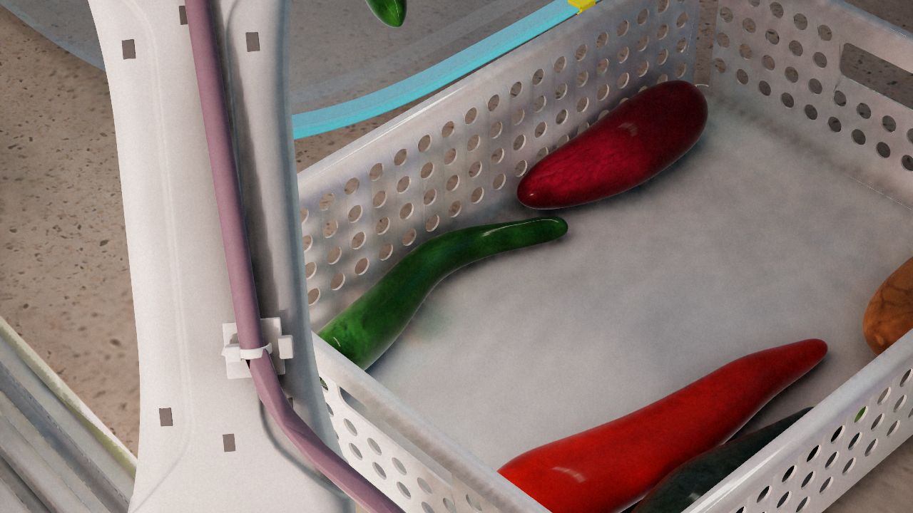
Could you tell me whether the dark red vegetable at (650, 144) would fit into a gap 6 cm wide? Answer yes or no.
Yes

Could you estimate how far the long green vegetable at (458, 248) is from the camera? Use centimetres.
The long green vegetable at (458, 248) sits about 81.6 cm away.

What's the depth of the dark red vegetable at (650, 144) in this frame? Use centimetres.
Roughly 85.0 cm.

